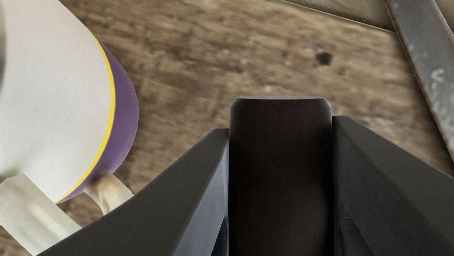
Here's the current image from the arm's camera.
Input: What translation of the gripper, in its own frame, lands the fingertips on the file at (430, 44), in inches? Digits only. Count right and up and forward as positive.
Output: [2.3, -0.9, 3.8]
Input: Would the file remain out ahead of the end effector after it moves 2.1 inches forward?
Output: yep
